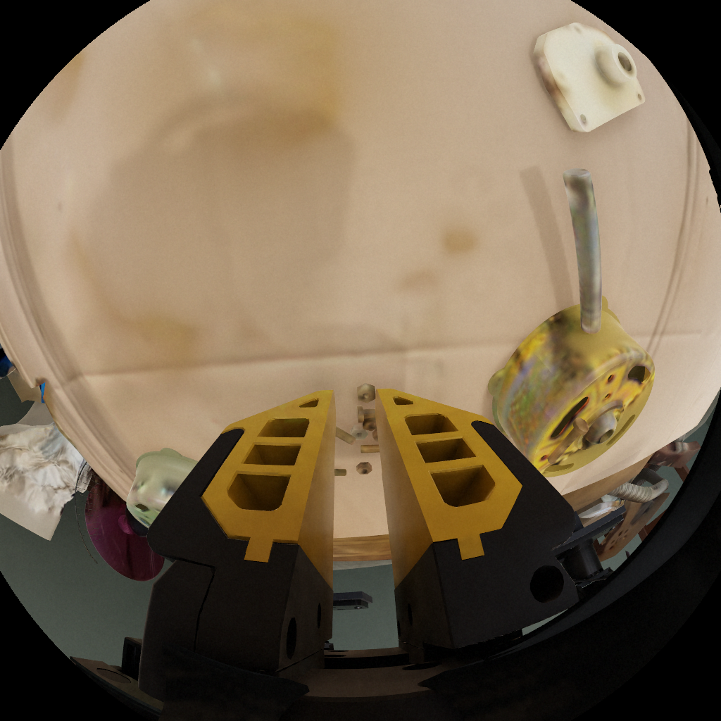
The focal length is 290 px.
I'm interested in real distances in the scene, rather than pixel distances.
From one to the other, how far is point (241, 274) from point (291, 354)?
3.3cm

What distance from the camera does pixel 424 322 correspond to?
0.314 feet

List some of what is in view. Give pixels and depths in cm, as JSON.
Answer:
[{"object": "gold motor housing", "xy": [610, 372], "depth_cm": 7.3}, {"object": "cream gearbox cover plate", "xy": [575, 116], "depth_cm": 4.8}]

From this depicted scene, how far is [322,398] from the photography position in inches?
3.30

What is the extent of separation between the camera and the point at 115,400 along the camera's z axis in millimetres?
108

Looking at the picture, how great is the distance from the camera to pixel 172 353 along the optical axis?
0.314 feet

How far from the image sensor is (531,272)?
8.6cm

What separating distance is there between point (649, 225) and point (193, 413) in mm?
225

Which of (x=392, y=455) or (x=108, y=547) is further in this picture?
(x=108, y=547)

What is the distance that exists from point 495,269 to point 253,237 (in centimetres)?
7.7

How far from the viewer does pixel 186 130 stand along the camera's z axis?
0.053m

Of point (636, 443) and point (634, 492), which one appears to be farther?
point (634, 492)

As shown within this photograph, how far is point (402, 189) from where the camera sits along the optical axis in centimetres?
7.1

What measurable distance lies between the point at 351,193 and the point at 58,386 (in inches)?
7.41

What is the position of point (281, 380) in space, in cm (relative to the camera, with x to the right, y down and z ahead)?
(-3.0, 0.8, 10.6)

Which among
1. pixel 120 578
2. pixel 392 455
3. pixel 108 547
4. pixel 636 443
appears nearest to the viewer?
pixel 392 455

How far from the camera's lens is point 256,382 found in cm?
10.6

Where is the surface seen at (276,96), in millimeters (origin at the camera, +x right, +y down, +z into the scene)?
(-23, -71, 52)
